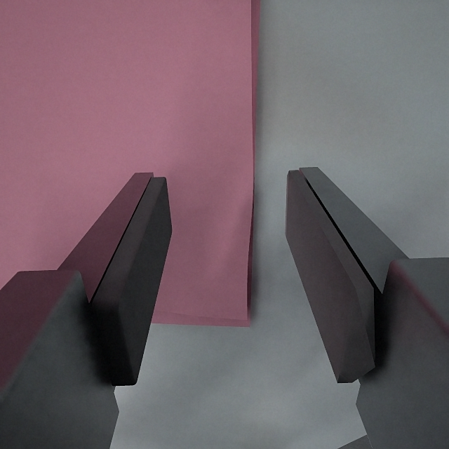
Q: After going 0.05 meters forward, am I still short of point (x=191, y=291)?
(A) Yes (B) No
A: (A) Yes
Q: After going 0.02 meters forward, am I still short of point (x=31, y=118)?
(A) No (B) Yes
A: (B) Yes
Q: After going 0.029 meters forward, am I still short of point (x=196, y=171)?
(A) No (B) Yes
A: (B) Yes
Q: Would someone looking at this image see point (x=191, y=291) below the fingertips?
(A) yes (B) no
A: (A) yes
